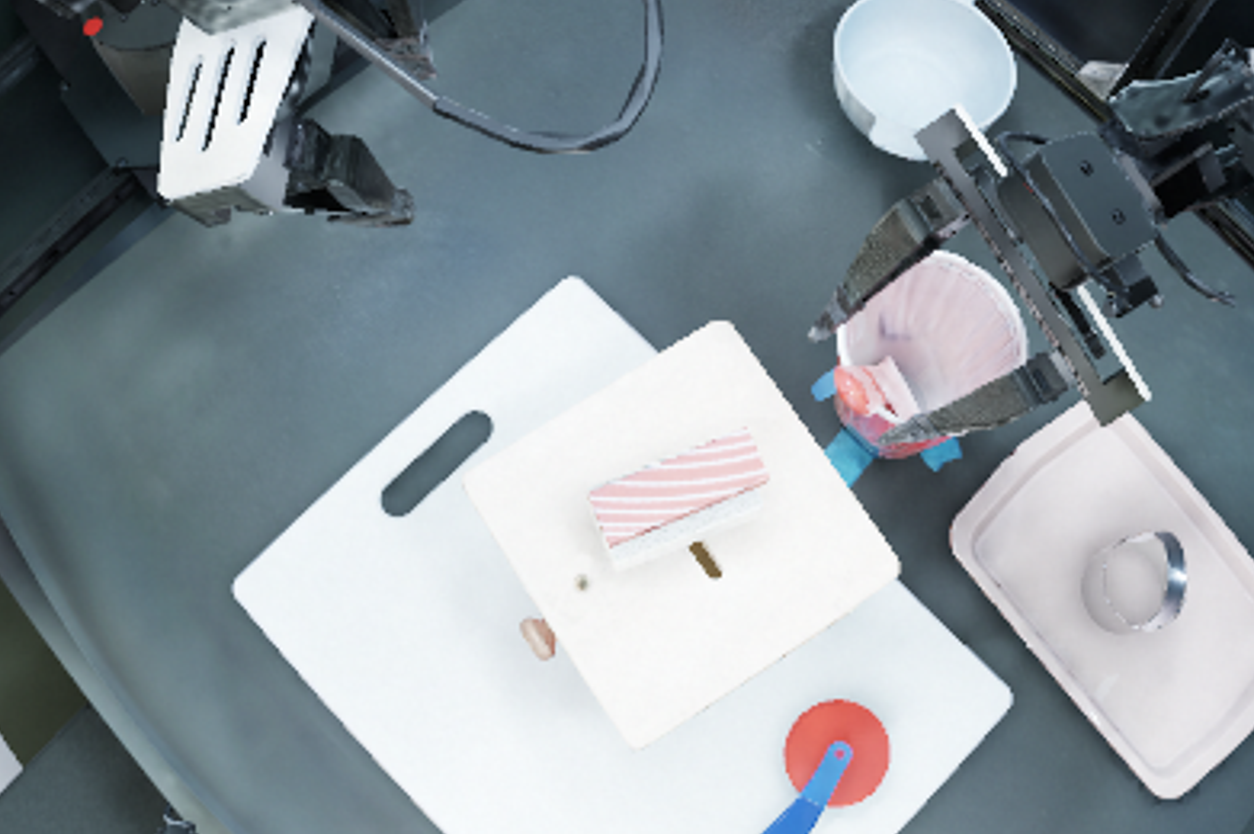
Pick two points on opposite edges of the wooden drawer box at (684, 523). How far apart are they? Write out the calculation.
Real span: about 16.8 cm
Endpoints: (523, 632), (812, 439)
Span in the image = sqrt((812 - 523)^2 + (632 - 439)^2) = 348 px
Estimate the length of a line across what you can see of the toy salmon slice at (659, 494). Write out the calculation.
Real span: about 7.6 cm
Endpoints: (597, 521), (759, 453)
Span in the image = sqrt((759 - 597)^2 + (521 - 453)^2) = 176 px
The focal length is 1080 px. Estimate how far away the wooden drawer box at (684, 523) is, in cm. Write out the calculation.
Depth = focal length * real span / span in the image = 1080 * 16.8 / 348 = 52.1 cm
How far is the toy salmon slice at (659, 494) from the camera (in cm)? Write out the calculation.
Depth = focal length * real span / span in the image = 1080 * 7.6 / 176 = 46.6 cm
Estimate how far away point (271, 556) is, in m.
0.581
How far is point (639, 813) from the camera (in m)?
0.553
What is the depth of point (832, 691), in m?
0.577
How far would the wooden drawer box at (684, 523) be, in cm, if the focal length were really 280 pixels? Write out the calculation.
Depth = focal length * real span / span in the image = 280 * 16.8 / 348 = 13.5 cm
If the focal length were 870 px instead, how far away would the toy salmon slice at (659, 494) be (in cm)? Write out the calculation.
Depth = focal length * real span / span in the image = 870 * 7.6 / 176 = 37.6 cm
